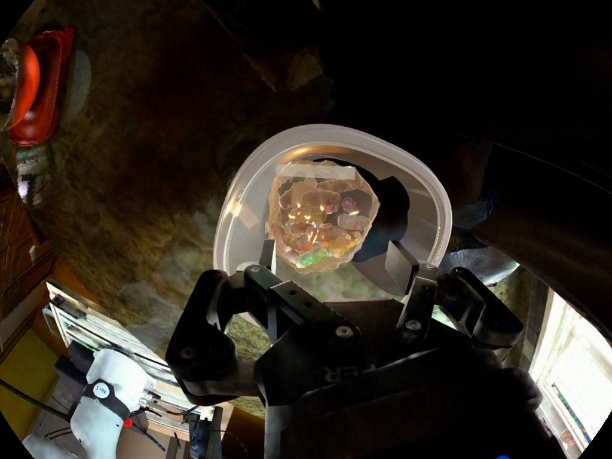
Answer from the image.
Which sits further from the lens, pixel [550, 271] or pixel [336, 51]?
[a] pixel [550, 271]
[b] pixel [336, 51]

b

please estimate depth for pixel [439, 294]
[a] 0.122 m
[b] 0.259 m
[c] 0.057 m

a

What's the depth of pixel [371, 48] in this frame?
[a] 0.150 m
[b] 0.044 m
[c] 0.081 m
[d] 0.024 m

a

